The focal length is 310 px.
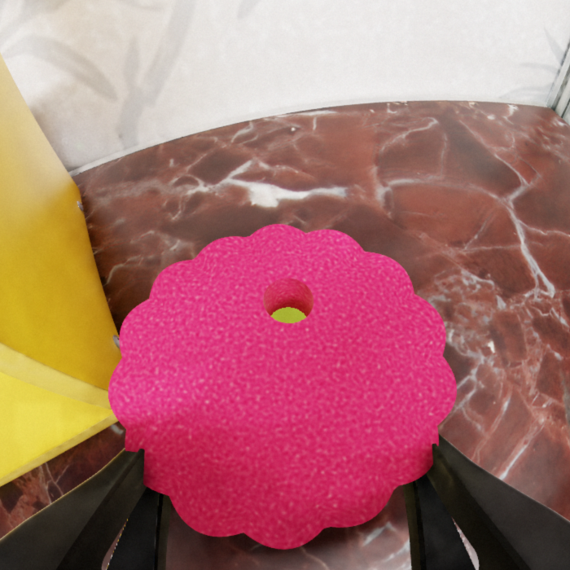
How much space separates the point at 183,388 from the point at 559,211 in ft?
0.95

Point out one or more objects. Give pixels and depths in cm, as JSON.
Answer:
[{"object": "pink round cleaning sponge", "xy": [247, 385], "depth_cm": 8.2}]

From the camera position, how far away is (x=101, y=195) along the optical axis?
0.22 metres

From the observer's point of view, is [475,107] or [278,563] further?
[475,107]

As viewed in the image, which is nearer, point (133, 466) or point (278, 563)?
point (133, 466)

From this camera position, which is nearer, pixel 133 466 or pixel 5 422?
pixel 133 466

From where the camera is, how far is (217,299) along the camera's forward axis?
9.6 cm

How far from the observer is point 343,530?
0.11 m

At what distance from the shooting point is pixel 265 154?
221 millimetres

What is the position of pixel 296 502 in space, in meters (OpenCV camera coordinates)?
(0.003, 0.055, 0.065)

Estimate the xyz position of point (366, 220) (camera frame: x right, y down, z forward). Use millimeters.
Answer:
(50, -40, 185)

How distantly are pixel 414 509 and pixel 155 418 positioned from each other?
0.08m

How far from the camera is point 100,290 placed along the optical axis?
0.17 metres

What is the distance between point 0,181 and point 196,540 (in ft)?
0.58

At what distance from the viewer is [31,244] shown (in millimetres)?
98

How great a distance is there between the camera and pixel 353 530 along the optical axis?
0.347 ft

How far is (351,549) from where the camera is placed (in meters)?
0.10

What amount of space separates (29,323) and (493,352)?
20.4 centimetres
